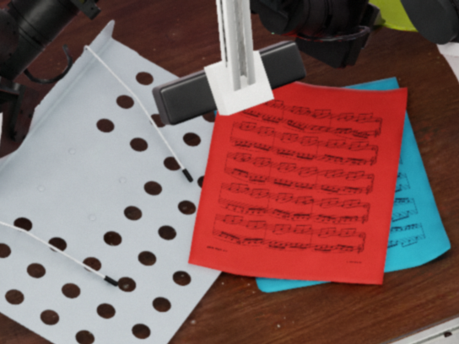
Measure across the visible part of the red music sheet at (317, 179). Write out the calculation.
Physical size ≈ 20.7 cm
Edges: (206, 165), (394, 190)
Apparent size = √((394 - 206)² + (190 - 165)²) = 190 px
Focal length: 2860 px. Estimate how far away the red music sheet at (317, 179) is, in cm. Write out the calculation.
Depth = focal length × physical size / apparent size = 2860 × 20.7 / 190 = 311.6 cm
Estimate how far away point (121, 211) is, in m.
3.070
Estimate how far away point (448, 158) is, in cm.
314.9
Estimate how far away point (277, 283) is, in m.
3.041
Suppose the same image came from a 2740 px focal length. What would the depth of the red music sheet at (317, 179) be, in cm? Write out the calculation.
Depth = focal length × physical size / apparent size = 2740 × 20.7 / 190 = 298.5 cm
